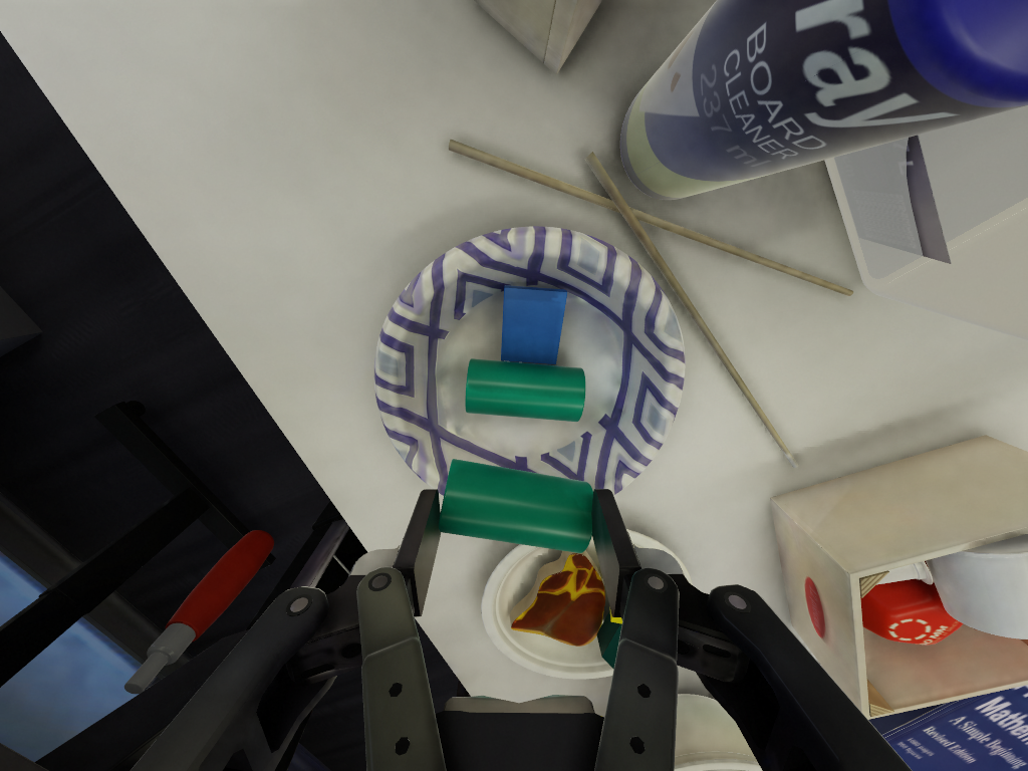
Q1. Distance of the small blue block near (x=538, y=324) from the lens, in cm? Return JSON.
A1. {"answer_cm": 18.0}

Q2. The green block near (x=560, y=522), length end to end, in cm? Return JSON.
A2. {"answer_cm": 5.8}

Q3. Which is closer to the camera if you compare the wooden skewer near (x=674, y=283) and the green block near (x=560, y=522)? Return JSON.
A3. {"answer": "green block"}

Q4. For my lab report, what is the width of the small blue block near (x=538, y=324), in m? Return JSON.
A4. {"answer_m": 0.029}

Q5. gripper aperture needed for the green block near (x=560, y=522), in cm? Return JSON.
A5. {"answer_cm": 2.8}

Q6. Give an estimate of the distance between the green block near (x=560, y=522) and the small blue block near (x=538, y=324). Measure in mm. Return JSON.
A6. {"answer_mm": 92}

